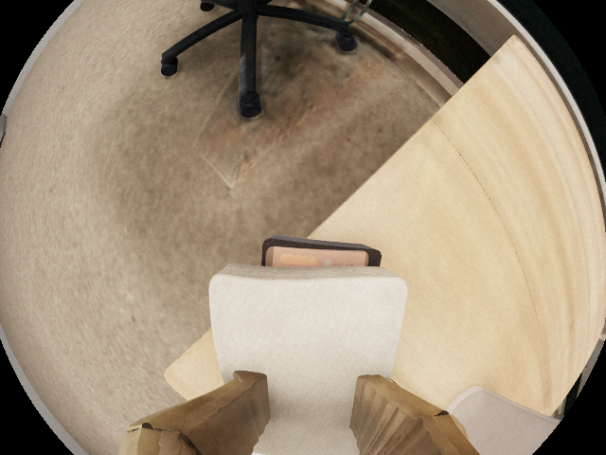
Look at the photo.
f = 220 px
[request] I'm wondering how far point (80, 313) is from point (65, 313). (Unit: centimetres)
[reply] About 18.4cm, straight-line.
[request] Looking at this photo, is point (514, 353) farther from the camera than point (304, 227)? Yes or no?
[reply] no
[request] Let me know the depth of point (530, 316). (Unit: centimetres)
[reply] 13.3cm, roughly.
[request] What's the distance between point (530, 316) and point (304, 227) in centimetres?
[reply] Looks like 51.8cm.
